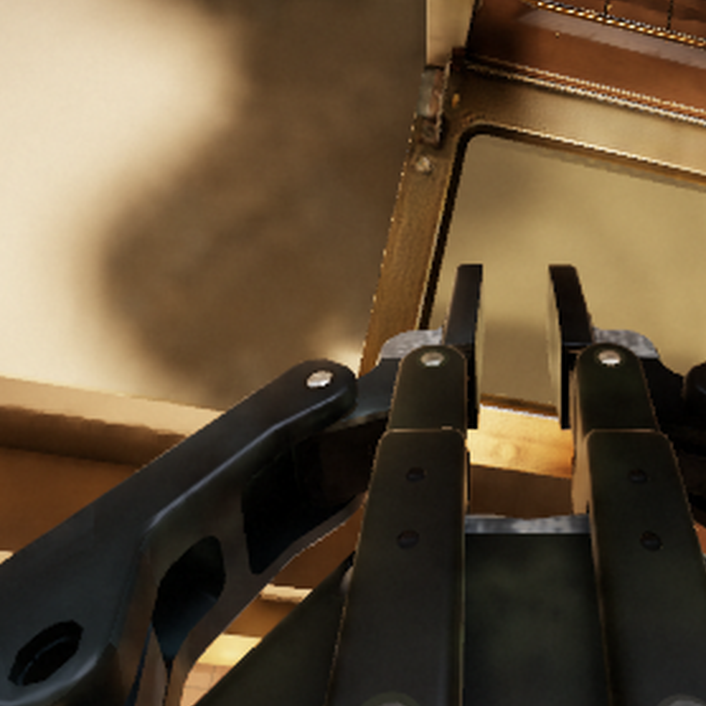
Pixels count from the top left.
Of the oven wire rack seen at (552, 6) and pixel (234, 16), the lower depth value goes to the oven wire rack seen at (552, 6).
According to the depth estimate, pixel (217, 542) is 10 cm from the camera.
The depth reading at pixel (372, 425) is 11 cm.
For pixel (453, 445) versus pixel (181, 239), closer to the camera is pixel (453, 445).
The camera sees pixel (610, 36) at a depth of 25 cm.
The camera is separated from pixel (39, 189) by 38 cm.
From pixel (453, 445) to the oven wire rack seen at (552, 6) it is 18 cm.
